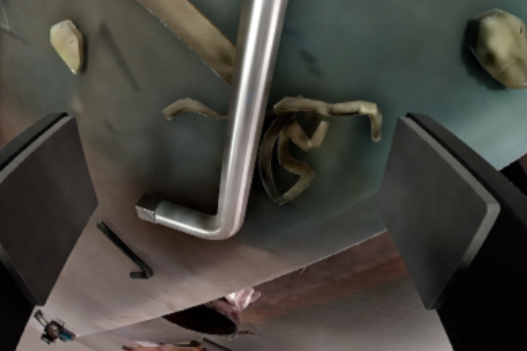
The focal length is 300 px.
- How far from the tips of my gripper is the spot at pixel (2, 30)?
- 165mm
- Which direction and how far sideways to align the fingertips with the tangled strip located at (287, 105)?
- 19mm to the right
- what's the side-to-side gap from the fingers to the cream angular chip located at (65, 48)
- 80mm to the left
